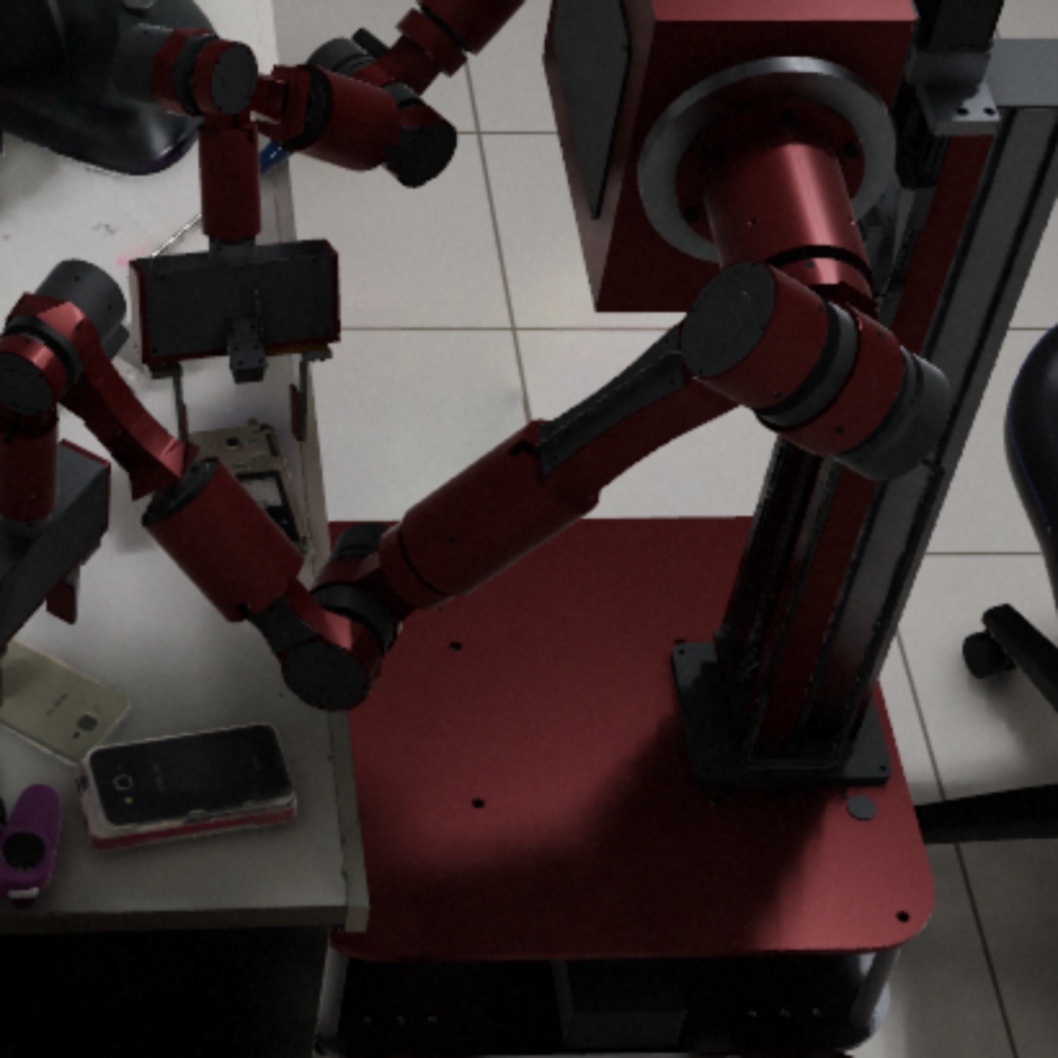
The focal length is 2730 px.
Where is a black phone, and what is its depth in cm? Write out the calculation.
Location: (132, 796)
Edges: (93, 790), (286, 761)
Size in the image = sqrt((286 - 93)**2 + (790 - 761)**2) = 195 px
Real size ~ 14.4 cm
Depth = focal length * real size / size in the image = 2730 * 14.4 / 195 = 201.6 cm
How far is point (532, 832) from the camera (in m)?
2.597
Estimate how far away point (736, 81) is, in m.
1.833
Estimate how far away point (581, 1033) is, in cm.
263.3
